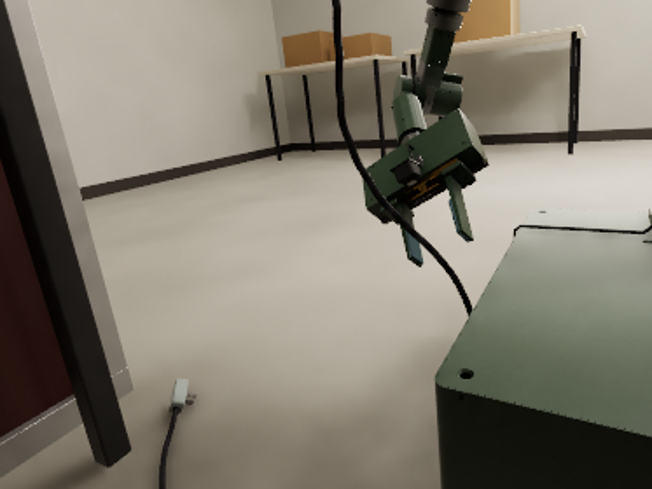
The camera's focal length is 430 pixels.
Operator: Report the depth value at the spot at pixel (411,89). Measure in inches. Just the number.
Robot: 24.0
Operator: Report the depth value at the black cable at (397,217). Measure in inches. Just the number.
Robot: 16.4
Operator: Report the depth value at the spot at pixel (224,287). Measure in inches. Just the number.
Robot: 46.9
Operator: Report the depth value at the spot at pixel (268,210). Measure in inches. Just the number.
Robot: 78.5
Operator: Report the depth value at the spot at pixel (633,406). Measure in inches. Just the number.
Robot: 10.5
